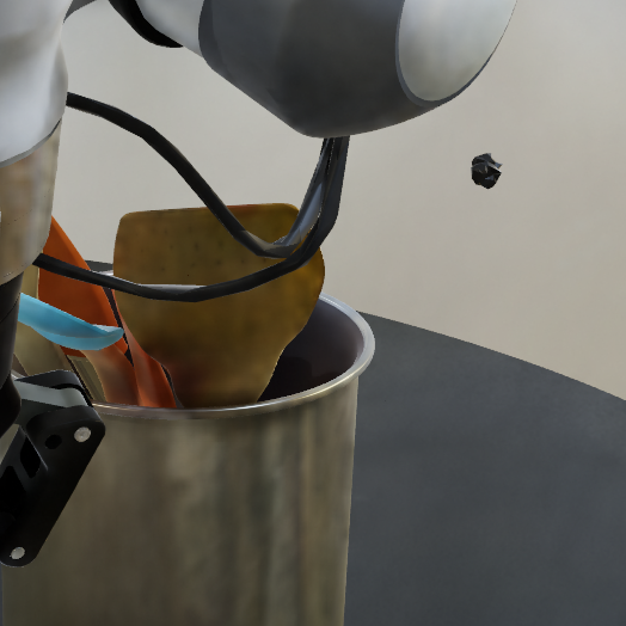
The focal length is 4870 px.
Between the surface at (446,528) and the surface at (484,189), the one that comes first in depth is the surface at (446,528).
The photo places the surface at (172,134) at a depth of 253 cm.
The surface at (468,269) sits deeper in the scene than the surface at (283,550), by 83 cm.
